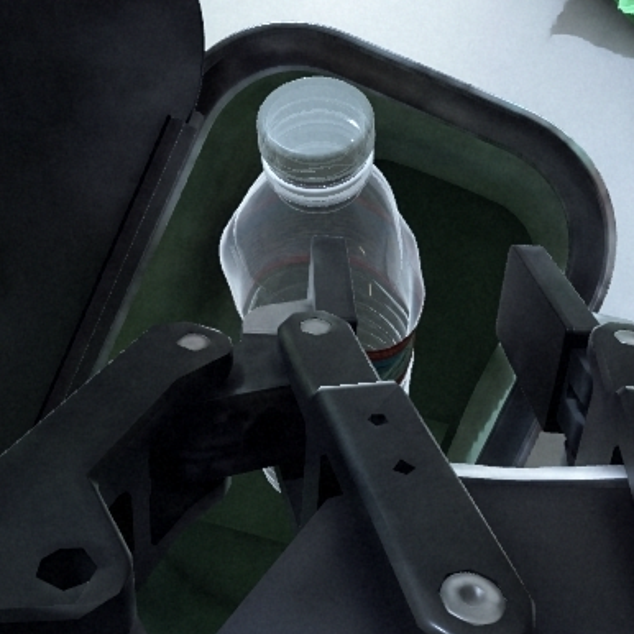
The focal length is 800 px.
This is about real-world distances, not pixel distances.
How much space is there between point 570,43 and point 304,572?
36.9cm

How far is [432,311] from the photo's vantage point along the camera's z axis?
36.8 cm

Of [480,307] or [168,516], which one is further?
[480,307]

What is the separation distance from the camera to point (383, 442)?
92 millimetres

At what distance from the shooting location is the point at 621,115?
38.8 cm

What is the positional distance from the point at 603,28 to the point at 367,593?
1.230 ft

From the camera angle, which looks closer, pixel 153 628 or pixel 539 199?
pixel 539 199

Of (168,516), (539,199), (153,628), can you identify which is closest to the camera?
(168,516)

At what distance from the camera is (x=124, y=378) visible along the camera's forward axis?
0.107 m

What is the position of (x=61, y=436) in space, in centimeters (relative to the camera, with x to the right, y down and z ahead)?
(-3.0, 1.4, 9.6)

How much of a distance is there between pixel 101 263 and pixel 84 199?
0.78 inches

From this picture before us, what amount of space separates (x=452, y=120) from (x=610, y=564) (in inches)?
5.32

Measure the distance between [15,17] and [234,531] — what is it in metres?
0.288

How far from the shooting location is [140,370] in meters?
0.109

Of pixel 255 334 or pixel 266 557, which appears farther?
pixel 266 557

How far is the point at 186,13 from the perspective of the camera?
0.616 ft

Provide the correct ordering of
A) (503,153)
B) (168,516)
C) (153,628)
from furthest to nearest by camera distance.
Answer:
(153,628) → (503,153) → (168,516)

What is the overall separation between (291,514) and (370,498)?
0.040 meters

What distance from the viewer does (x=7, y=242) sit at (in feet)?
0.574

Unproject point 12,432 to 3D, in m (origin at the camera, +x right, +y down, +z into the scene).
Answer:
(-0.076, 0.029, 0.203)

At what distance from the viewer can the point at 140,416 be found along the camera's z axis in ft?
0.329

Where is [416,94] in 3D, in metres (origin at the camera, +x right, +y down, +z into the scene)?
(0.025, -0.056, 0.200)

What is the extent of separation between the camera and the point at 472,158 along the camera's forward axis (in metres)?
0.257
